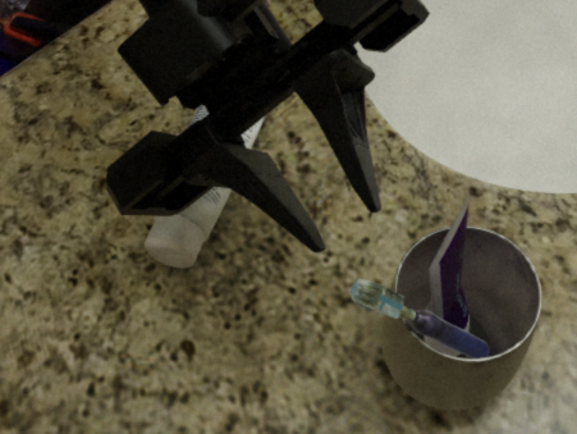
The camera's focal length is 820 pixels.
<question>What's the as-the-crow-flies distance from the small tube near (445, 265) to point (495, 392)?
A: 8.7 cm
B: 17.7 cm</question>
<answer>A: 8.7 cm</answer>
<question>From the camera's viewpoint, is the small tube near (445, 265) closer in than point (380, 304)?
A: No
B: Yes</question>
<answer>A: No</answer>
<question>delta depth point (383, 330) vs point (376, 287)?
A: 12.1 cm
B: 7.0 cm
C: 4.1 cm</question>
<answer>A: 12.1 cm</answer>
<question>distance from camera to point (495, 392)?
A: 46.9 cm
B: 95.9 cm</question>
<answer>A: 46.9 cm</answer>
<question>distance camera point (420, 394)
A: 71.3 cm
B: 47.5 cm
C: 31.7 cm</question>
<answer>B: 47.5 cm</answer>
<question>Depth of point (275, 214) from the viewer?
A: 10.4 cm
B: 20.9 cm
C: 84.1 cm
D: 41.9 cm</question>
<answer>D: 41.9 cm</answer>
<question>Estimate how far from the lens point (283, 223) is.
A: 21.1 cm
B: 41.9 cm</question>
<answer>B: 41.9 cm</answer>
